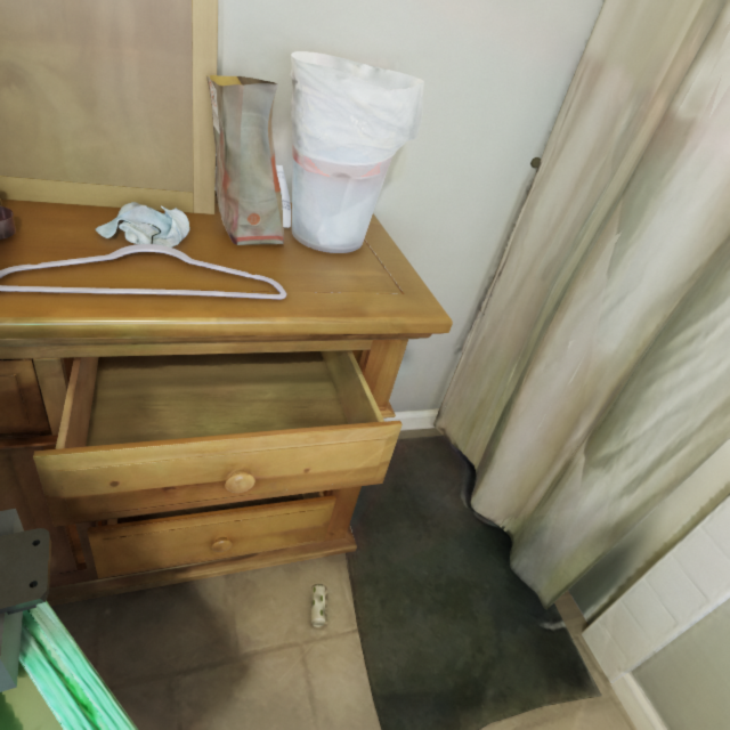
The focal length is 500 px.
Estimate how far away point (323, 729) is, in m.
1.123
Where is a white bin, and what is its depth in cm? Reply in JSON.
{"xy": [345, 168], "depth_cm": 90.7}
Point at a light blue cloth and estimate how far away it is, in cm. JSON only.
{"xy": [131, 217], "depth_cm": 93.2}
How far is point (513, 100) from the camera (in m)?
1.220
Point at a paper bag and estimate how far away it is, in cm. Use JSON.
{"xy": [242, 167], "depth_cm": 89.7}
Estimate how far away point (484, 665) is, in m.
1.297
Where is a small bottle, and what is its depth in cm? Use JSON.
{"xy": [316, 589], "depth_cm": 133.3}
